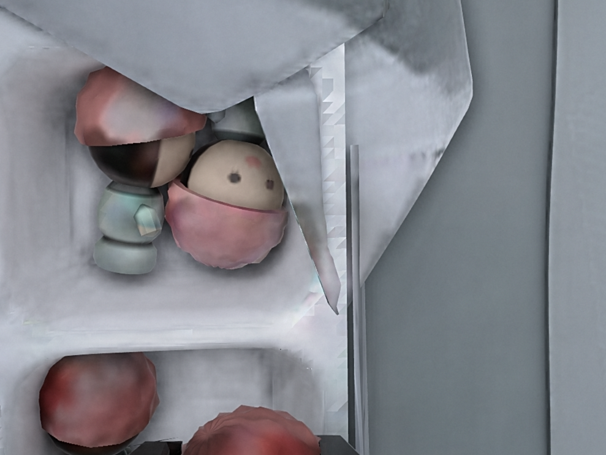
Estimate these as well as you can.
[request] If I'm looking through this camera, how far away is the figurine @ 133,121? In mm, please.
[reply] Approx. 120 mm.
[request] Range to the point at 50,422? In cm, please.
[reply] Approx. 12.5 cm.
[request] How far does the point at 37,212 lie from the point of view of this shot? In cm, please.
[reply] Approx. 12.6 cm.
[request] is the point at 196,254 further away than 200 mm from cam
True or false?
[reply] False.
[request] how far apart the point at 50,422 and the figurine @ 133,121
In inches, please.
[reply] Approx. 1.8 in.
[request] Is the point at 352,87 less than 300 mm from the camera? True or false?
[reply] True.
